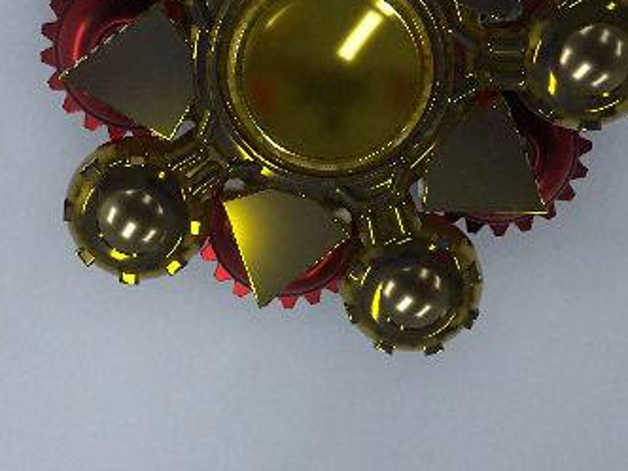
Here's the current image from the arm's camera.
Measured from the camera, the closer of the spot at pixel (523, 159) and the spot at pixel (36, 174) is the spot at pixel (523, 159).
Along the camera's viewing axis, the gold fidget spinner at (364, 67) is 11.8 cm out.
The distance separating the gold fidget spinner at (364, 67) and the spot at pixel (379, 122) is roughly 0.6 cm.
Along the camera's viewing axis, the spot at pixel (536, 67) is 11.8 cm out.
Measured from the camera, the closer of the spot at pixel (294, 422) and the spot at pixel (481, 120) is the spot at pixel (481, 120).
